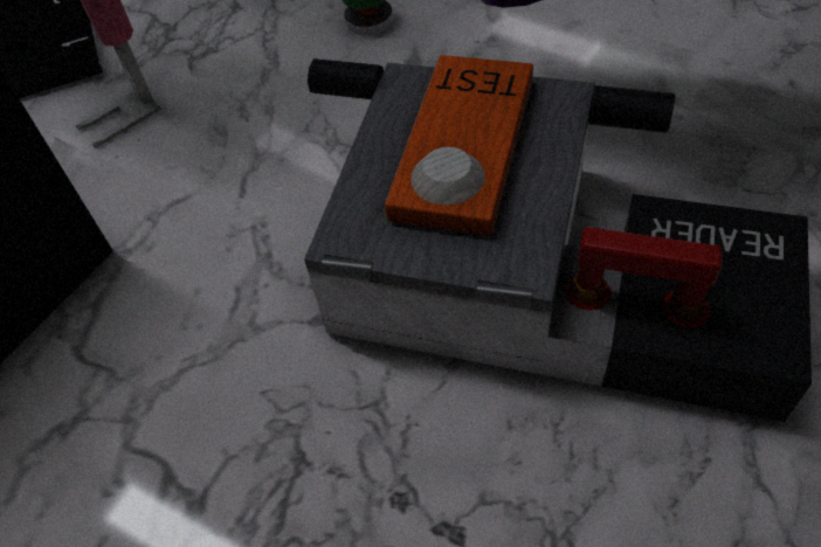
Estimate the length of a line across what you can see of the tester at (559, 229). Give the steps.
True size: about 14.1 cm
Edges: (531, 372), (588, 81)
Apparent size = sqrt((588 - 531)^2 + (372 - 81)^2) = 297 px
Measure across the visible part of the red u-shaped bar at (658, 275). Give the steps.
True size: about 5.1 cm
Edges: (577, 262), (713, 285)
Apparent size = sqrt((713 - 577)^2 + (285 - 262)^2) = 138 px
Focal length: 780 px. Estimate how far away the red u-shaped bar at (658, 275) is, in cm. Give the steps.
Depth = focal length * true size / apparent size = 780 * 5.1 / 138 = 28.8 cm
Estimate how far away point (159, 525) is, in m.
0.33
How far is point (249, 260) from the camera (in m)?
0.41
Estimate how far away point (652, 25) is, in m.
0.48
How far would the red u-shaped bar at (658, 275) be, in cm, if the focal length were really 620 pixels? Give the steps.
Depth = focal length * true size / apparent size = 620 * 5.1 / 138 = 22.9 cm
